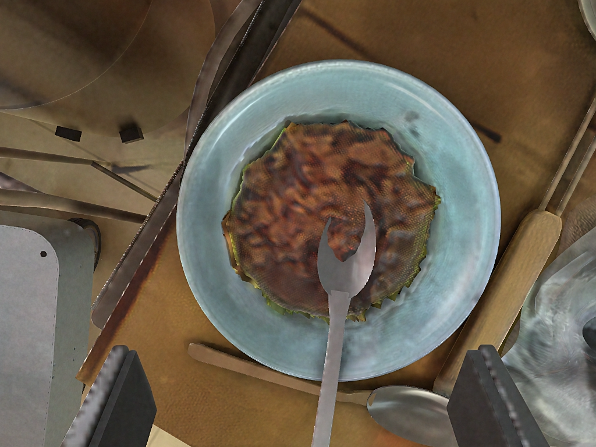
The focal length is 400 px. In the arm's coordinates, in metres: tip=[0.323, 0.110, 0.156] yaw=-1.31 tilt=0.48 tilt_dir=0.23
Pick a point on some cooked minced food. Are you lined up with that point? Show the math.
Cooked minced food: at (284, 234)
Where the gripper would land: (297, 268)
Offset right in the picture: about -0.008 m
Offset up in the picture: about 0.022 m
Picture right, in the arm's axes = (cos(yaw), sin(yaw)) = (cos(-1.31), sin(-1.31)) = (0.258, -0.966)
Picture up, in the arm's axes = (-sin(yaw), cos(yaw)) = (0.966, 0.258)
Move = offset right * picture right + offset up * picture up = -0.008 * (0.258, -0.966) + 0.022 * (0.966, 0.258) = (0.019, 0.013) m
Target = tip + move = (0.323, 0.110) + (0.019, 0.013) = (0.342, 0.123) m
Length of the move = sqrt(0.019^2 + 0.013^2) = 0.023 m
Lined up (within 0.02 m)? 0.023 >= 0.02, so no
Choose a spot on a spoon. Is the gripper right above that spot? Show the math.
Spoon: at (343, 288)
Where the gripper would land: (297, 268)
Offset right in the picture: about 0.028 m
Offset up in the picture: about -0.011 m
Picture right, in the arm's axes = (cos(yaw), sin(yaw)) = (cos(-1.31), sin(-1.31)) = (0.258, -0.966)
Picture up, in the arm's axes = (-sin(yaw), cos(yaw)) = (0.966, 0.258)
Move = offset right * picture right + offset up * picture up = 0.028 * (0.258, -0.966) + (-0.011) * (0.966, 0.258) = (-0.003, -0.030) m
Target = tip + move = (0.323, 0.110) + (-0.003, -0.030) = (0.320, 0.080) m
Length of the move = sqrt((-0.003)^2 + (-0.030)^2) = 0.030 m
Lined up (within 0.02 m)? 0.030 >= 0.02, so no
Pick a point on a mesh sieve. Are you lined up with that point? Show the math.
Mesh sieve: at (492, 304)
Where the gripper would land: (297, 268)
Offset right in the picture: about 0.130 m
Offset up in the picture: about -0.028 m
Picture right, in the arm's axes = (cos(yaw), sin(yaw)) = (cos(-1.31), sin(-1.31)) = (0.258, -0.966)
Picture up, in the arm's axes = (-sin(yaw), cos(yaw)) = (0.966, 0.258)
Move = offset right * picture right + offset up * picture up = 0.130 * (0.258, -0.966) + (-0.028) * (0.966, 0.258) = (0.006, -0.133) m
Target = tip + move = (0.323, 0.110) + (0.006, -0.133) = (0.329, -0.023) m
Length of the move = sqrt(0.006^2 + (-0.133)^2) = 0.133 m
Lined up (within 0.02 m)? 0.133 >= 0.02, so no
